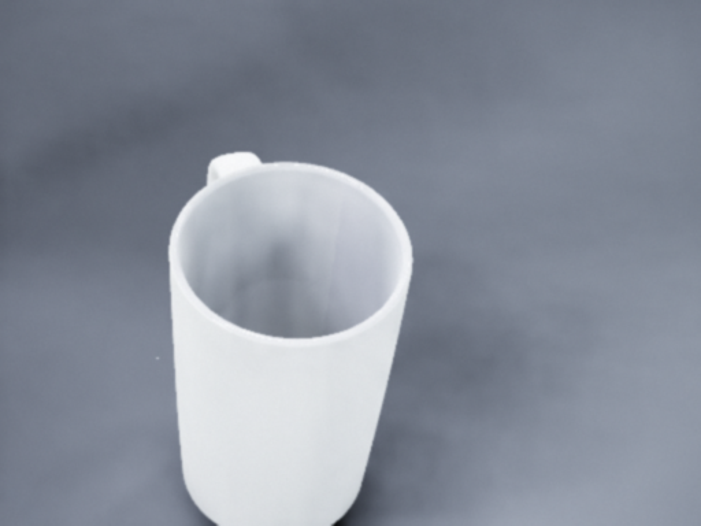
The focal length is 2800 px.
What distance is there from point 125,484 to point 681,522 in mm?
213

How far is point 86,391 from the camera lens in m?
1.09

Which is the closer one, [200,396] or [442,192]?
[200,396]

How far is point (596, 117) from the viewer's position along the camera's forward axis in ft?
3.96

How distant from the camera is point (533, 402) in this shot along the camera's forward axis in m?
1.10

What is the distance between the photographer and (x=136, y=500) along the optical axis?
1059 mm

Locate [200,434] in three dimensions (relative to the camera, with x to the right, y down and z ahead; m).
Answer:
(-0.054, 0.062, 1.013)

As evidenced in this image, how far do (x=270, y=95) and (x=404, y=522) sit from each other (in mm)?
228

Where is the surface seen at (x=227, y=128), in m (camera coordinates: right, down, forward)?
(-0.052, -0.057, 1.188)

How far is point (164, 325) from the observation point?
3.659 feet

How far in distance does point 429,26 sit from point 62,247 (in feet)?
0.68

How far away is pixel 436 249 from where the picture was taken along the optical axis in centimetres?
115.1

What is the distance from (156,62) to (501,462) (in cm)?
25.2

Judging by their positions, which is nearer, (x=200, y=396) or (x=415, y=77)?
(x=200, y=396)

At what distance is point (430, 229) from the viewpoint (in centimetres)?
115.9

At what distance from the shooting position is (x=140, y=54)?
3.979 feet
